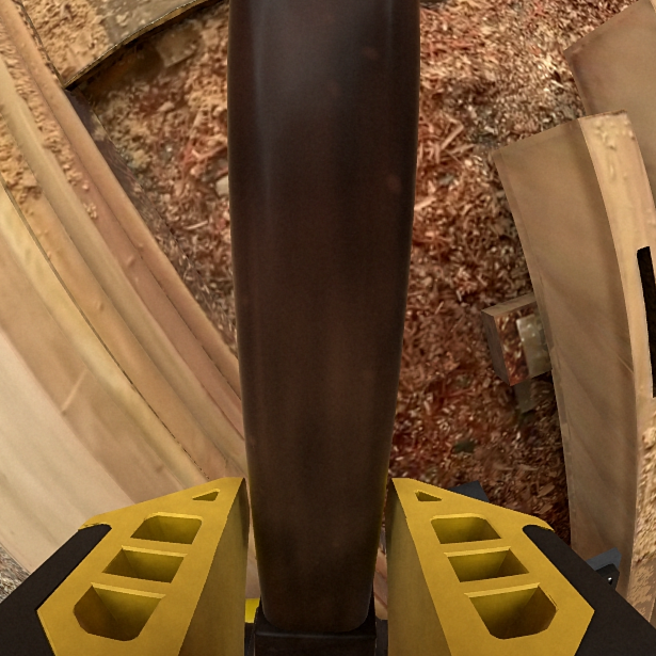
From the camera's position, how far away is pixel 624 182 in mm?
220

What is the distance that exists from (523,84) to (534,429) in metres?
0.395

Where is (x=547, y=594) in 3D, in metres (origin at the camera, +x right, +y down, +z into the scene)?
(0.030, 0.035, 0.044)

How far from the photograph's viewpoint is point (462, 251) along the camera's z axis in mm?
415

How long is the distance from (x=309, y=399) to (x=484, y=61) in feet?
1.475

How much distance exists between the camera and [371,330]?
0.209ft

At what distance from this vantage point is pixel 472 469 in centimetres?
48.5

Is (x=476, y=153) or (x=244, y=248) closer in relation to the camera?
(x=244, y=248)

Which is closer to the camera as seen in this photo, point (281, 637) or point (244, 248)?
point (244, 248)

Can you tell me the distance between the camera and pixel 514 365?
40.2 centimetres

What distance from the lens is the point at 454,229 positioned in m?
0.409

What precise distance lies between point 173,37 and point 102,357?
0.303 metres

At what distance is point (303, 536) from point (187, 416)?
0.284m

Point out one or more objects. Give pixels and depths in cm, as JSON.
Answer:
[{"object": "wooden rail", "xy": [609, 373], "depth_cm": 28.6}]

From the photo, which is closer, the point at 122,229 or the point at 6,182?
the point at 6,182

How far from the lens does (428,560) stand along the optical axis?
0.183 feet

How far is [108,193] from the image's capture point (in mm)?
335

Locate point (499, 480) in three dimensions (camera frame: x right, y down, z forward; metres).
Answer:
(0.219, 0.190, 0.492)
